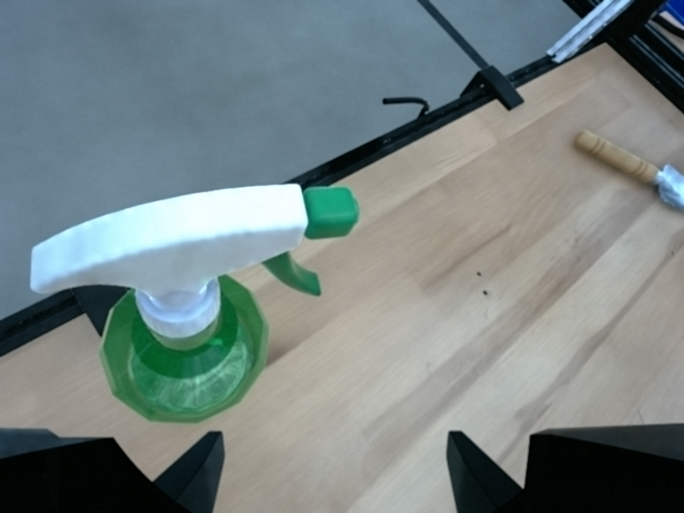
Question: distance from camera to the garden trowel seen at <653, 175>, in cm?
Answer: 43.1 cm

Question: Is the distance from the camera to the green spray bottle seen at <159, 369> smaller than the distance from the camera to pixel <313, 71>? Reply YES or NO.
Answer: YES

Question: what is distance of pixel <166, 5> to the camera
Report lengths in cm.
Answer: 158.5 cm

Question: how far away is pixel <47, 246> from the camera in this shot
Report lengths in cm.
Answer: 11.5 cm

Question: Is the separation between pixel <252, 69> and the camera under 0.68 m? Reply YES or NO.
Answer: NO

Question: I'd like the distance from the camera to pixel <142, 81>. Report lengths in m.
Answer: 1.413 m

